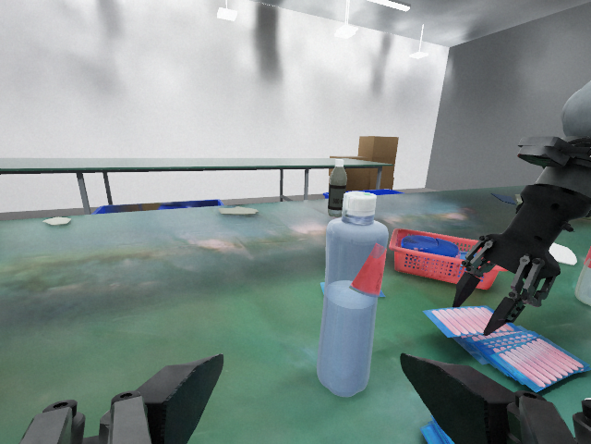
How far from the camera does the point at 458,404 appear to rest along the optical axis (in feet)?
0.275

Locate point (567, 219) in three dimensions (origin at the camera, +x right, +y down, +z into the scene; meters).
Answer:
(0.332, -0.003, 0.322)

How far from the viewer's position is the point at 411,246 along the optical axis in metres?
0.599

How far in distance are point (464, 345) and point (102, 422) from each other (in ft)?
1.501

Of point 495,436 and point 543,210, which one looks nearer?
point 495,436

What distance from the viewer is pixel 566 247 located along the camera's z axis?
760mm

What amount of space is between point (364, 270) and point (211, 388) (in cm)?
17.4

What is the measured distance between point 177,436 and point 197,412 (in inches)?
0.64

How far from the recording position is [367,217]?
25.3 centimetres

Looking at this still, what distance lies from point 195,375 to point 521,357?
17.53 inches

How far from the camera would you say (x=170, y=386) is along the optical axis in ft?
0.269

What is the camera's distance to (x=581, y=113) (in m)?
0.312

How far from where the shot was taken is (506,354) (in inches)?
14.06

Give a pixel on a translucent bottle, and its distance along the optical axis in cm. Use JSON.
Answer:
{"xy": [342, 305], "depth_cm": 26.8}

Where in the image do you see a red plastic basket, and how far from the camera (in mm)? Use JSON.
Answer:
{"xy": [402, 253], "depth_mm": 581}

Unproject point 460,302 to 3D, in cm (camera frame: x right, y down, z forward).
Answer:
(25.1, 12.3, 40.1)

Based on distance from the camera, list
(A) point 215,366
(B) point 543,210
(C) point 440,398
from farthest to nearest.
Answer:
(B) point 543,210 > (A) point 215,366 > (C) point 440,398

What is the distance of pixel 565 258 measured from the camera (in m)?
0.688

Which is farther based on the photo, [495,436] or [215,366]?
[215,366]
